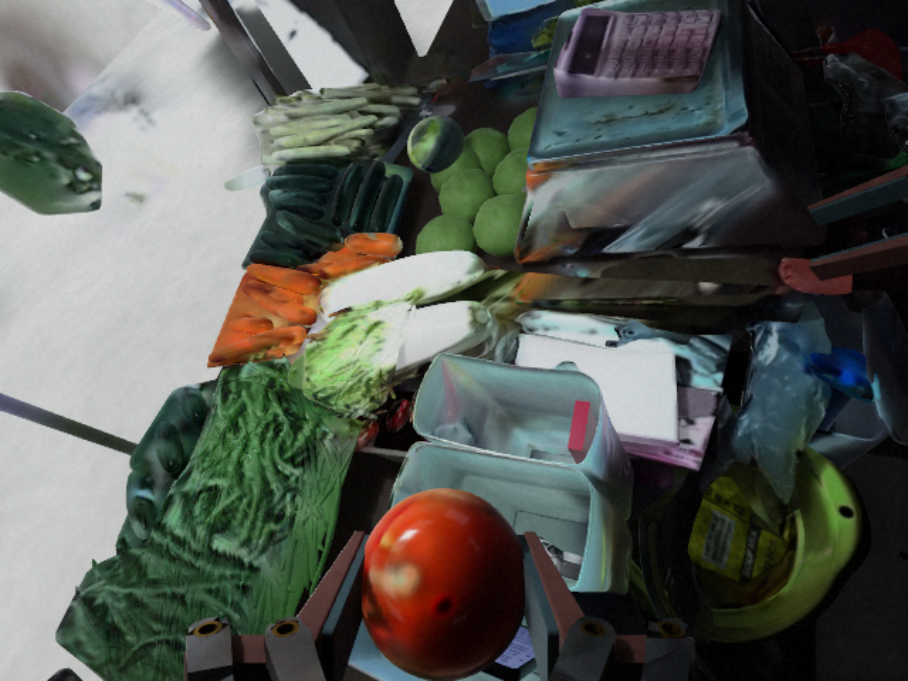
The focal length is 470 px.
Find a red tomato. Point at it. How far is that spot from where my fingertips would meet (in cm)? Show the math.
Where the fingertips would meet: at (445, 554), depth ≈ 18.1 cm
Red tomato: at (417, 565), depth ≈ 14.6 cm
Forward = object depth - fingertip depth = 14.6 - 18.1 = -3.5 cm
Right of the fingertips ≈ -0.8 cm
Down from the fingertips ≈ -1.3 cm
Total distance = √(forward² + right² + down²) = √((-3.5)² + (-0.8)² + (-1.3)²) = 3.8 cm
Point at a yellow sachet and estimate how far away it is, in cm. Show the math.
Position in the image: (738, 542)
Edges: (692, 529), (770, 569)
Span in pixels = √((770 - 692)² + (569 - 529)²) = 88 px
True span ≈ 9.8 cm
Distance from the camera = focal length × true span / span in pixels = 470 × 9.8 / 88 = 52.3 cm
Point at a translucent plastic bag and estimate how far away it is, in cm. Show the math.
Position in the image: (785, 413)
Edges: (772, 486), (793, 323)
Span in pixels = √((793 - 772)² + (486 - 323)²) = 164 px
True span ≈ 17.9 cm
Distance from the camera = focal length × true span / span in pixels = 470 × 17.9 / 164 = 51.3 cm
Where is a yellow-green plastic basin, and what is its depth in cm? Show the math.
Position in the image: (823, 480)
Edges: (753, 642), (850, 478)
Span in pixels = √((850 - 753)² + (642 - 478)²) = 191 px
True span ≈ 20.1 cm
Distance from the camera = focal length × true span / span in pixels = 470 × 20.1 / 191 = 49.5 cm
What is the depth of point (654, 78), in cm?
46.1
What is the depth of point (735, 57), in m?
0.455
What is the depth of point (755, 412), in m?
0.513
